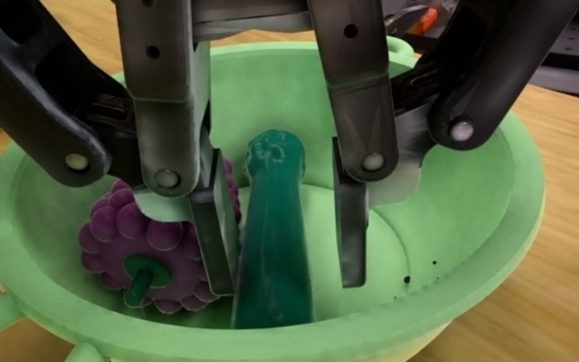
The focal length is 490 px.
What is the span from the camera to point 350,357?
8.8 cm

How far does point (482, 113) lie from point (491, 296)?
0.300ft

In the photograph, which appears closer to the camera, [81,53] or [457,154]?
[81,53]

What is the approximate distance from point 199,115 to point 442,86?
51mm

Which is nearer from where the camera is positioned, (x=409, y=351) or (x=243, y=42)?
(x=409, y=351)

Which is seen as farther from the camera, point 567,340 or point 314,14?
point 567,340

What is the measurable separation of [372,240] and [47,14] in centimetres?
13.0

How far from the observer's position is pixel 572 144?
240mm

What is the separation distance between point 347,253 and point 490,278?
0.036 metres

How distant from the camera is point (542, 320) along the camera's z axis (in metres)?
0.158

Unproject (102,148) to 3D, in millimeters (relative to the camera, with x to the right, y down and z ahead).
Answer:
(-40, -7, 104)

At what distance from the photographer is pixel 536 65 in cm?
9.2

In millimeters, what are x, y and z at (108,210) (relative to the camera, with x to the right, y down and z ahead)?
(-53, 9, 145)

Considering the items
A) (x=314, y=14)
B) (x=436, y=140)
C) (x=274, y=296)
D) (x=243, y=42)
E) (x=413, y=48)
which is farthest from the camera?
(x=413, y=48)

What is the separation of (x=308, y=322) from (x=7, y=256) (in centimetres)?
7.6

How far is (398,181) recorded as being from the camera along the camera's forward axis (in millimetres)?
114

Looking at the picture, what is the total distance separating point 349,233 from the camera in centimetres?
12.0

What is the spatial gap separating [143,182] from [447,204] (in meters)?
0.109

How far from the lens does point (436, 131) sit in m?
0.101

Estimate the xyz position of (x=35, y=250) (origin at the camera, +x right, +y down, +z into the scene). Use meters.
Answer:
(-0.069, 0.019, 0.134)

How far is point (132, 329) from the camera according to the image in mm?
92

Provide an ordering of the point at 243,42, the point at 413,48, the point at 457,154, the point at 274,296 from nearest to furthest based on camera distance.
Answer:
the point at 274,296 < the point at 457,154 < the point at 243,42 < the point at 413,48

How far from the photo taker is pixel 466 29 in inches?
4.35
